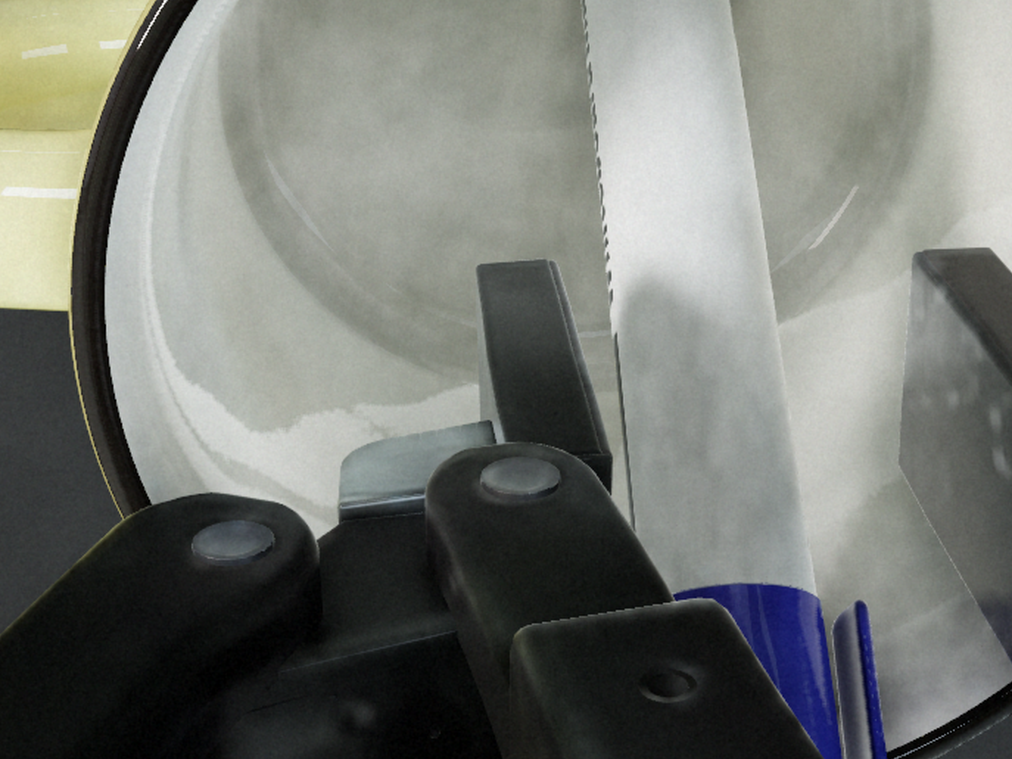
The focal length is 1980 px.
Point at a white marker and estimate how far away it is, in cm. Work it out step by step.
Location: (697, 148)
Edge pixels: (599, 201), (755, 178)
Span in pixels = sqrt((755 - 599)^2 + (201 - 178)^2) = 158 px
Physical span: about 1.5 cm
Distance = focal length * physical span / span in pixels = 1980 * 1.5 / 158 = 18.8 cm
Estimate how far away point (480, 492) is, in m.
0.125
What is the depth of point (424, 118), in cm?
23.2
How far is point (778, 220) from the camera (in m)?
0.238
